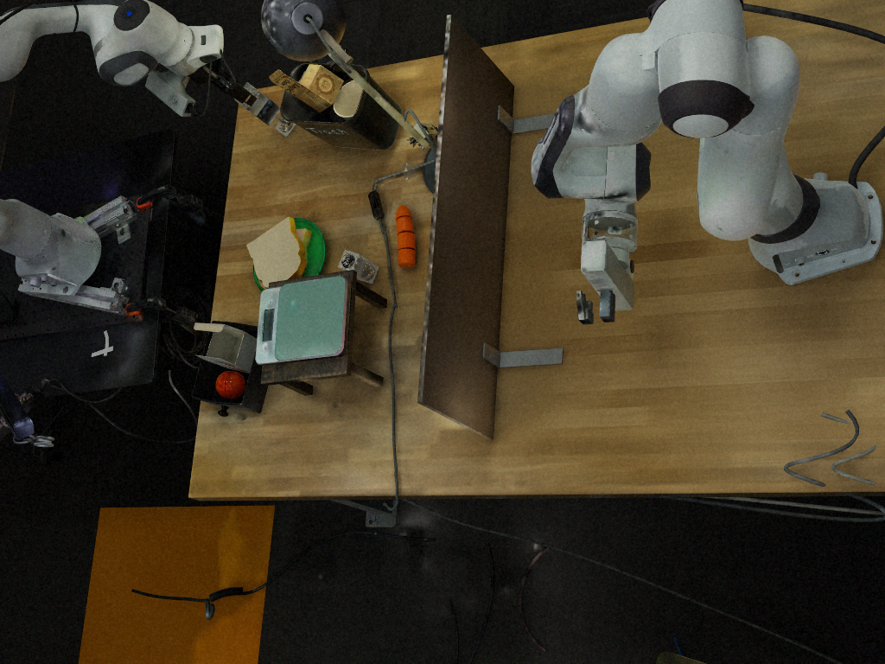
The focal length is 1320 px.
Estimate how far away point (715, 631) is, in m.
2.847
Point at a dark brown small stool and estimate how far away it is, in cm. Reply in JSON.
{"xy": [334, 369], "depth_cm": 244.2}
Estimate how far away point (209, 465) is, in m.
2.699
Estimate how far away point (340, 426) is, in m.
2.576
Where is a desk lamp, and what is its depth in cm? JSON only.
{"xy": [296, 20], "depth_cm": 224.7}
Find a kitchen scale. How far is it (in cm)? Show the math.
Position in the image: (282, 329)
Opposite edges: (298, 281), (307, 361)
Apparent span = √((307 − 298)² + (361 − 281)²) = 81 px
Real span ≈ 15.8 cm
Distance from the camera = focal length × real span / apparent span = 1320 × 15.8 / 81 = 257.5 cm
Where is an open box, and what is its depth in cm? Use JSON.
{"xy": [241, 351], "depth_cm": 265.1}
